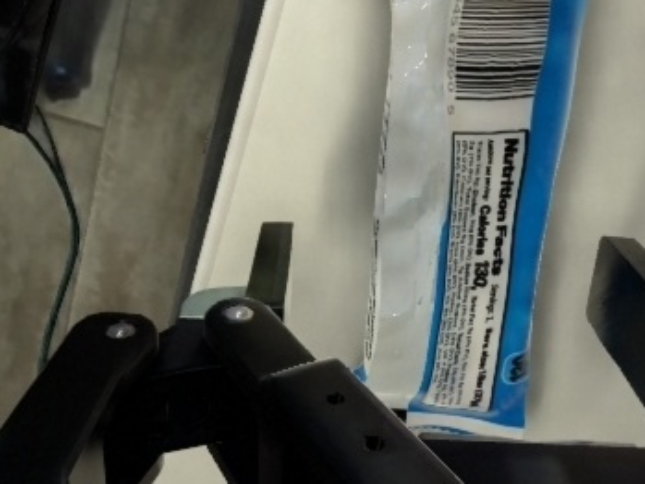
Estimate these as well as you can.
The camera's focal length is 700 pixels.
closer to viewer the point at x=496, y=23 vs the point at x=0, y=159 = the point at x=496, y=23
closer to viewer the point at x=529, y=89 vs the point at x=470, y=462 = the point at x=470, y=462
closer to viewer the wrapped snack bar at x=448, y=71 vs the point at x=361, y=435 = the point at x=361, y=435
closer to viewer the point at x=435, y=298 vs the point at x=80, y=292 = the point at x=435, y=298
